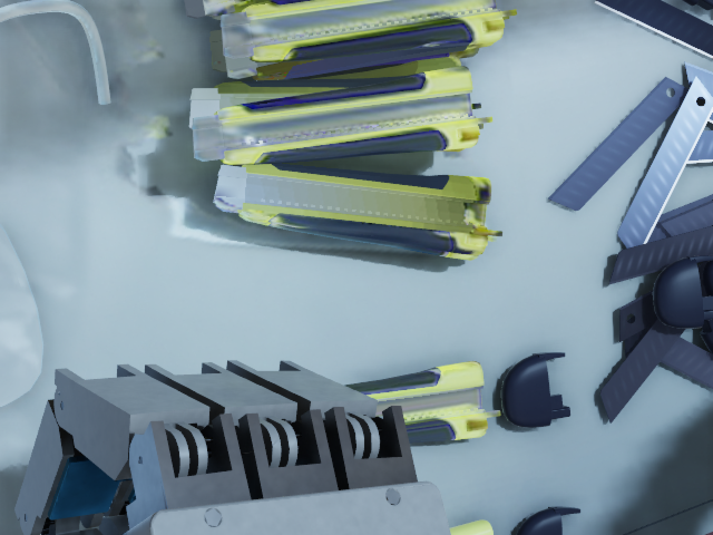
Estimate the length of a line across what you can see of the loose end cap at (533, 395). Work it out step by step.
Real size ~ 3.7 cm
Edge pixels: (530, 355), (537, 426)
Size in pixels = sqrt((537 - 530)**2 + (426 - 355)**2) = 71 px
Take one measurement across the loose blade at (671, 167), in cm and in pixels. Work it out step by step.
Real size ~ 1.7 cm
Edge pixels: (654, 158), (681, 172)
Size in pixels = sqrt((681 - 654)**2 + (172 - 158)**2) = 30 px
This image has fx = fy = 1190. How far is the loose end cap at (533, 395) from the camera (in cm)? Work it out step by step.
Depth = focal length * real size / size in pixels = 1190 * 3.7 / 71 = 62.0 cm
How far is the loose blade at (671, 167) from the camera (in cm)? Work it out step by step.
Depth = focal length * real size / size in pixels = 1190 * 1.7 / 30 = 67.4 cm
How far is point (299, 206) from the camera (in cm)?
55.0
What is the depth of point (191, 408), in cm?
36.1
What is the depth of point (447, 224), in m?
0.573
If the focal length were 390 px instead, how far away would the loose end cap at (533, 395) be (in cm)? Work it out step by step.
Depth = focal length * real size / size in pixels = 390 * 3.7 / 71 = 20.3 cm
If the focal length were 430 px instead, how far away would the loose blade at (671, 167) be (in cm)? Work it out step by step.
Depth = focal length * real size / size in pixels = 430 * 1.7 / 30 = 24.4 cm
